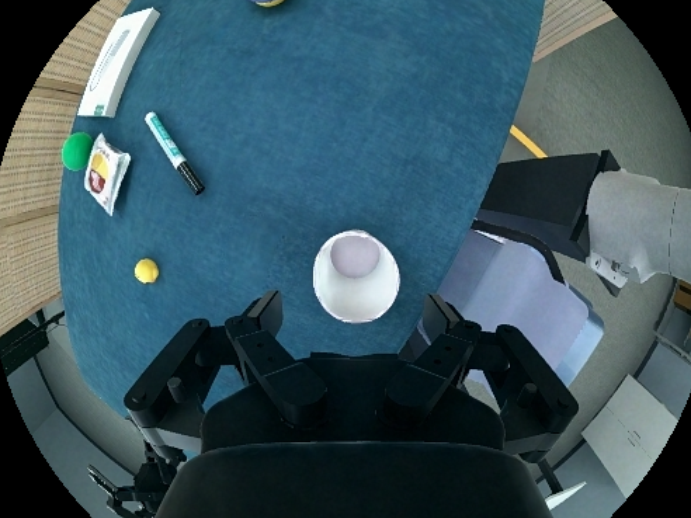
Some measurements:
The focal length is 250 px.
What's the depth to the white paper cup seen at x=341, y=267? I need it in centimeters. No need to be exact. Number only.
27
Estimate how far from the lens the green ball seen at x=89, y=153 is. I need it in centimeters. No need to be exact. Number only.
22
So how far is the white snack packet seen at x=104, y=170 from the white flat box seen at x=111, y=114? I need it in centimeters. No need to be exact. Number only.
10
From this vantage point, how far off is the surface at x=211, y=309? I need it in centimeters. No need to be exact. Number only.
29
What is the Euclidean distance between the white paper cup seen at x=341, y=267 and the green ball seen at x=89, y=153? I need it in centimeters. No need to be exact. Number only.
44
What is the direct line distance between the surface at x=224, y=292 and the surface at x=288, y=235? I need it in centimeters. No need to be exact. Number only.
11
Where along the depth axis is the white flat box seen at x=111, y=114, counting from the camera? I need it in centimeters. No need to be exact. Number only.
22
